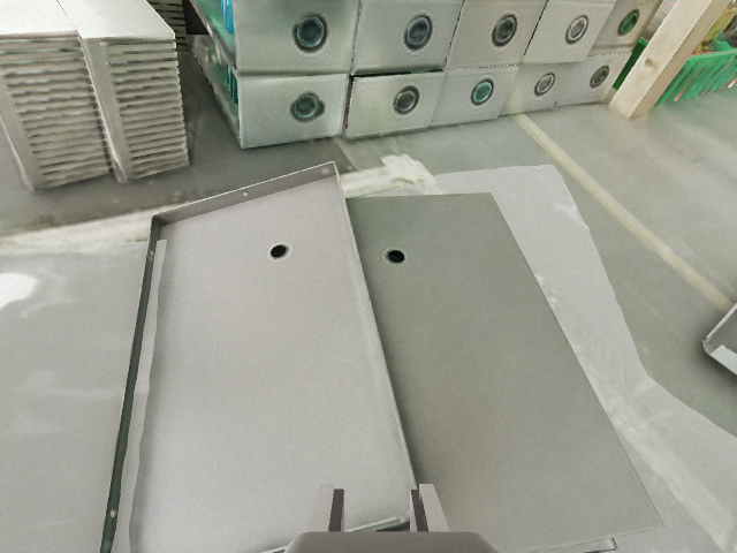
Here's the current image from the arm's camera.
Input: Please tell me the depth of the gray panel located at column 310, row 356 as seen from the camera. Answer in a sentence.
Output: Relative to the camera, the gray panel located at column 310, row 356 sits at a depth of 24.5 centimetres.
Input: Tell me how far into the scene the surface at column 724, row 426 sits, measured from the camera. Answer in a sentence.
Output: The depth of the surface at column 724, row 426 is 31.0 centimetres.
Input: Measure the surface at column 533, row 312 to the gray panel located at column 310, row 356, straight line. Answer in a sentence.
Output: The Euclidean distance from the surface at column 533, row 312 to the gray panel located at column 310, row 356 measures 14.3 centimetres.
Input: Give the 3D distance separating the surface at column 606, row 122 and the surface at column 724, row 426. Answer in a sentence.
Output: The Euclidean distance from the surface at column 606, row 122 to the surface at column 724, row 426 measures 43.0 centimetres.
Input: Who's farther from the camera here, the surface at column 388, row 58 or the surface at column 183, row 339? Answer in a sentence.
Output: Of the surface at column 388, row 58 and the surface at column 183, row 339, the one farther from the camera is the surface at column 388, row 58.
